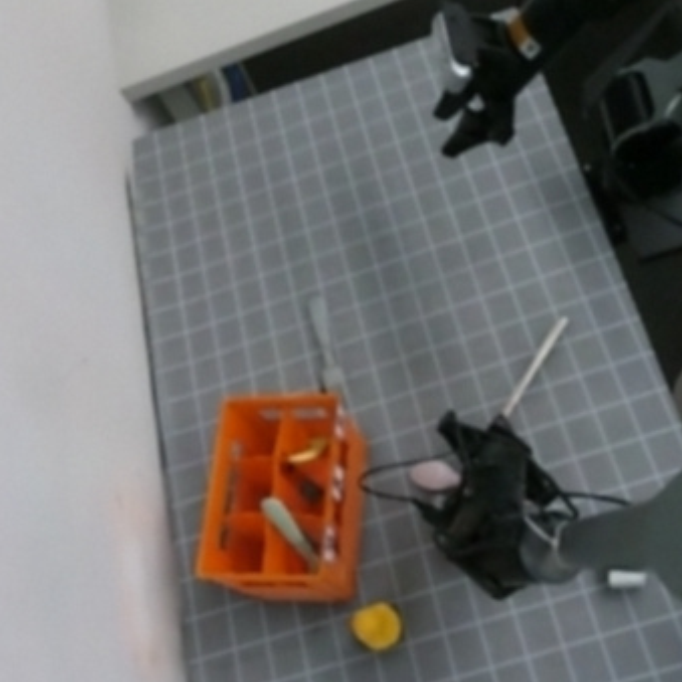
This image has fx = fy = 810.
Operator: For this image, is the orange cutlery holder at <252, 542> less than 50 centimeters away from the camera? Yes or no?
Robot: no
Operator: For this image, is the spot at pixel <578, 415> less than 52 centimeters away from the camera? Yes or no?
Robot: no
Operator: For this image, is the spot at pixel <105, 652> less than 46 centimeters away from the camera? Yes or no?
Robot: no
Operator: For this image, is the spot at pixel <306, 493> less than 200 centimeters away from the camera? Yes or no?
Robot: yes
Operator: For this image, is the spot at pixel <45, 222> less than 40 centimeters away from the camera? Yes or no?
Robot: no
